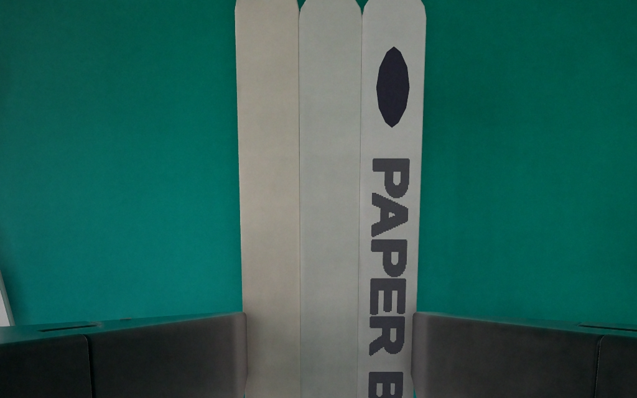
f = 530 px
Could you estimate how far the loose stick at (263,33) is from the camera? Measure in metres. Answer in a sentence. Looking through the camera, the loose stick at (263,33) is about 0.081m away.
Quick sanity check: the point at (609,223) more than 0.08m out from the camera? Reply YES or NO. YES
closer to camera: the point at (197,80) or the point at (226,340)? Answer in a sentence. The point at (197,80) and the point at (226,340) differ in depth, and the closer of them is the point at (226,340).
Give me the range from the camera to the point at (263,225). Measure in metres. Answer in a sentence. The distance between the lens and the point at (263,225) is 0.087m.
